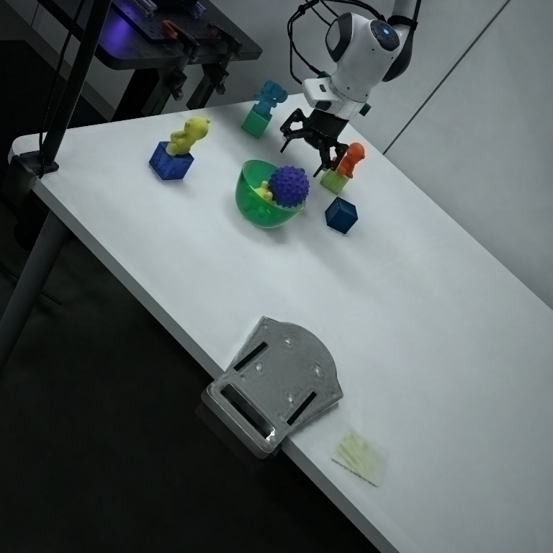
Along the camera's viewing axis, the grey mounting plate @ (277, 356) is 97 centimeters out.
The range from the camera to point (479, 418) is 121 centimeters.
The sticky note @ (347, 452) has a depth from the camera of 93 centimeters.
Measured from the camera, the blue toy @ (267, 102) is 146 centimeters away.
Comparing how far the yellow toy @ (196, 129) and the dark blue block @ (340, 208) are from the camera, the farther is the dark blue block.
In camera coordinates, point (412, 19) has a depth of 120 centimeters.
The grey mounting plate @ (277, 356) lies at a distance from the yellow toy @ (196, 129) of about 46 centimeters.
